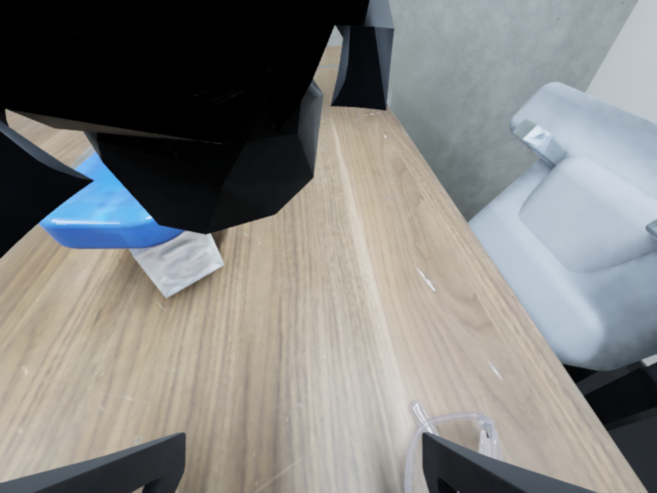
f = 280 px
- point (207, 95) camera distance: 0.6 in.
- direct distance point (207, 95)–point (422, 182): 13.8 in.
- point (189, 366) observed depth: 7.6 in.
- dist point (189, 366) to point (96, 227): 4.2 in.
